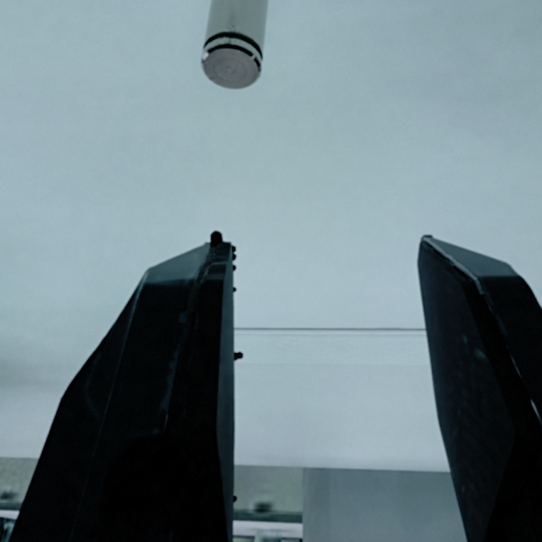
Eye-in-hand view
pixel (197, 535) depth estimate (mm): 69
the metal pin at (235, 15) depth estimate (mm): 117
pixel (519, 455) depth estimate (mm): 60
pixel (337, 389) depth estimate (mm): 541
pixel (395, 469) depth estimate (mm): 943
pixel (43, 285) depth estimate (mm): 372
